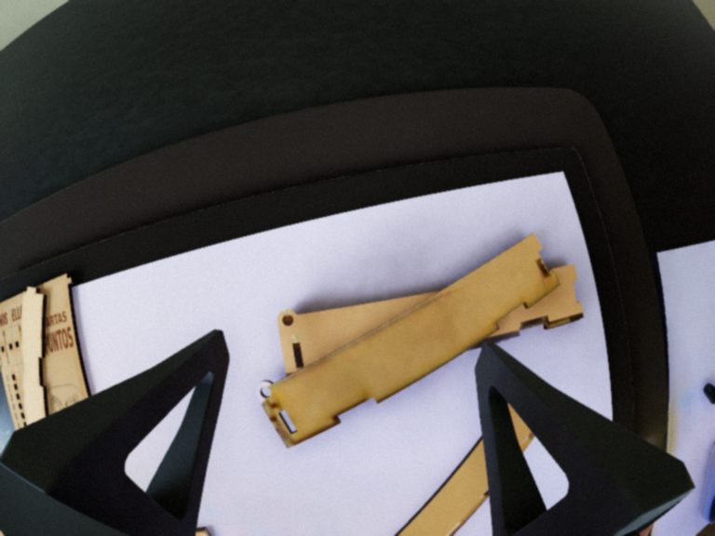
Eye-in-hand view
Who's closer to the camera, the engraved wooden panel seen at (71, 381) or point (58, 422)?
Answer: Point (58, 422).
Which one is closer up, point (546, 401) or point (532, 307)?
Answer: Point (546, 401).
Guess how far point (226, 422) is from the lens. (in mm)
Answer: 128 millimetres.
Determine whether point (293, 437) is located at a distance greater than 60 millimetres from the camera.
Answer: Yes.
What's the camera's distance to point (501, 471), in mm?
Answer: 83 millimetres.
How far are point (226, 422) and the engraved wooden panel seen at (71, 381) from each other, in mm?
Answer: 90 millimetres.
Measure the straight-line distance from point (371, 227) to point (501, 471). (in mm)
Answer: 104 millimetres.
